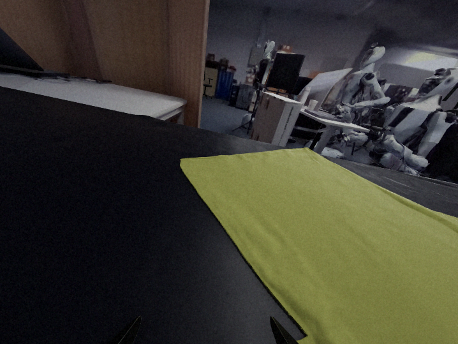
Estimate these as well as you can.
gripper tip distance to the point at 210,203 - 14.5cm
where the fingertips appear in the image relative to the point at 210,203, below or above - below
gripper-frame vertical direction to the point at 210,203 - up
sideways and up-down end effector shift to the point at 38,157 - left by 29.8cm; up by 13.8cm
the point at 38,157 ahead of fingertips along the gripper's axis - 15.5cm
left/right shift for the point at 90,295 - left by 9.8cm
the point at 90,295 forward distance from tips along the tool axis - 2.4cm
